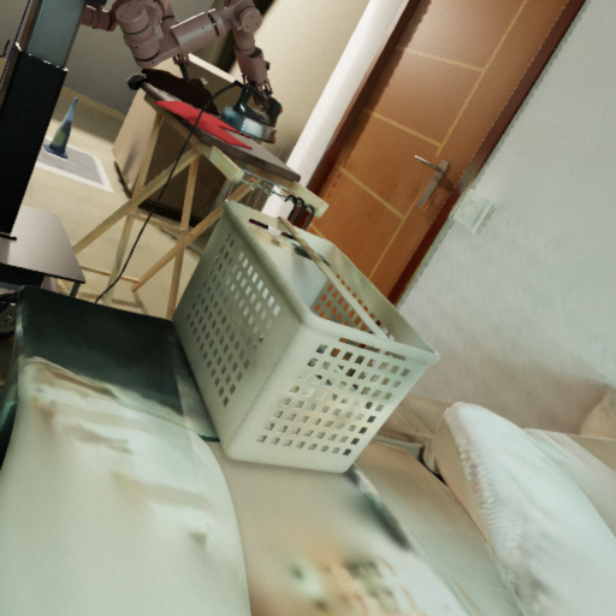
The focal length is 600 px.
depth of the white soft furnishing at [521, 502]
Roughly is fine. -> approx. 110 cm
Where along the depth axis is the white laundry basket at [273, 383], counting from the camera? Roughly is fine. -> approx. 89 cm
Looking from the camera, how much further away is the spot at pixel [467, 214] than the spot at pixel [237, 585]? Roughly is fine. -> approx. 134 cm
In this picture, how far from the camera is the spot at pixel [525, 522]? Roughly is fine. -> approx. 108 cm
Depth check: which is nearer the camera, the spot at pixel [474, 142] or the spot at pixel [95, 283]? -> the spot at pixel [474, 142]
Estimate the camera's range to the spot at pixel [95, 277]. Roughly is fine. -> approx. 279 cm
